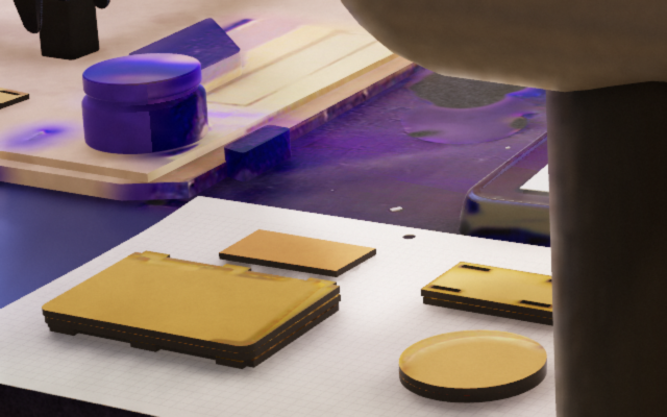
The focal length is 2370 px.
[request] Please estimate how far the point at (220, 157) lies from the tabbed panel @ (226, 310). Use a full sentence.
[reply] Measured in 3D, the distance from the point at (220, 157) to the tabbed panel @ (226, 310) is 211mm.
[request] Please estimate how far the dark round jar @ (125, 93) lies from the point at (243, 305). Use a full sentence.
[reply] Measured in 3D, the distance from the dark round jar @ (125, 93) to the point at (243, 305) is 219mm.
[request] Please estimate how far the point at (250, 313) lies from the point at (156, 122). Use a full sentence.
[reply] Measured in 3D, the distance from the point at (250, 313) to the point at (156, 122) is 222mm.
[request] Please estimate how far the point at (364, 258) lies from the point at (193, 264). Use a full sentence.
[reply] Measured in 3D, the distance from the point at (364, 258) to the point at (193, 264) is 75mm.
[request] Depth estimate for the dark round jar @ (125, 93), please. Use a full sentence.
[reply] From the viewpoint of this photo, the dark round jar @ (125, 93) is 1143mm away.
[request] camera to the tabbed panel @ (226, 310) distance pls
Use a full sentence.
[reply] In camera coordinates, the tabbed panel @ (226, 310) has a depth of 953mm.
[request] Which is farther out, the point at (220, 157) or the point at (499, 278)? Use a full sentence.
[reply] Of the point at (220, 157) and the point at (499, 278), the one farther from the camera is the point at (220, 157).
